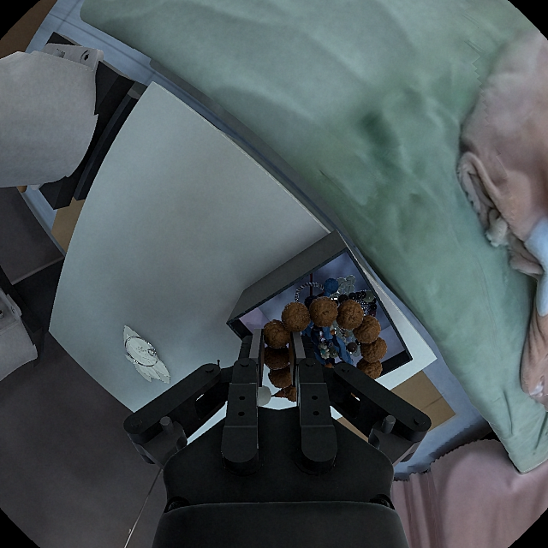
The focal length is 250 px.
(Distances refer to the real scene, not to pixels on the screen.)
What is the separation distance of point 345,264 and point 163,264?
0.583 ft

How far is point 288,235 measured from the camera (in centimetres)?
21.1

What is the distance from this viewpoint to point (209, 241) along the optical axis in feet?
0.73

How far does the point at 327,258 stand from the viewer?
0.16 metres

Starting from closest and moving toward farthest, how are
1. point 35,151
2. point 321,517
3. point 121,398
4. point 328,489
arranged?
point 321,517 → point 328,489 → point 35,151 → point 121,398

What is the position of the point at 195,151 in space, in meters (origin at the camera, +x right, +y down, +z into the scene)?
(-0.068, -0.107, 0.192)

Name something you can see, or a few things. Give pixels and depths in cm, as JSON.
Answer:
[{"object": "brown bead bracelet", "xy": [360, 324], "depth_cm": 15.4}]

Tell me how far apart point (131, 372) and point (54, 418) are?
0.48 metres

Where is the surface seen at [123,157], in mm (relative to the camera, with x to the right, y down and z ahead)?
(-151, -118, 199)

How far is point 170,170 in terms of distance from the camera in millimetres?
201

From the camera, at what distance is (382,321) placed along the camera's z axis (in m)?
0.23

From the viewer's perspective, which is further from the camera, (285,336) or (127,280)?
(127,280)

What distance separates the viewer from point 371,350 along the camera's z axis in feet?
0.51

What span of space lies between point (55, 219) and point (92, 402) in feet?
2.38

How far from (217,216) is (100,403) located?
755mm

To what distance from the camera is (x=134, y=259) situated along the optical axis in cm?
24.1

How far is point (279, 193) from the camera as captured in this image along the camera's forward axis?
19.7cm

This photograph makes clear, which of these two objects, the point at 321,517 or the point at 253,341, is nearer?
the point at 321,517
